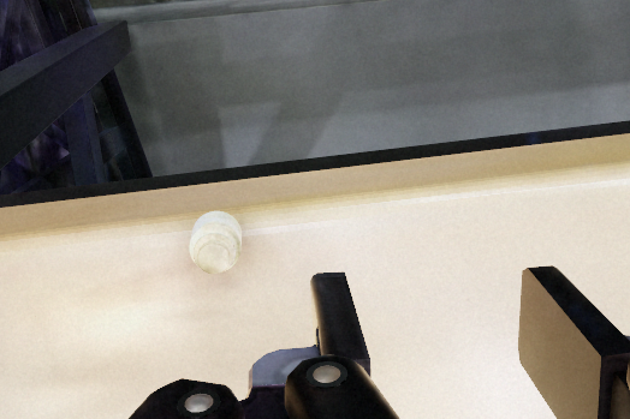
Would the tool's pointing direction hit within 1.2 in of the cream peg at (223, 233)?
No.

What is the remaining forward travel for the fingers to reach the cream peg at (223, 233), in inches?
2.0 in.

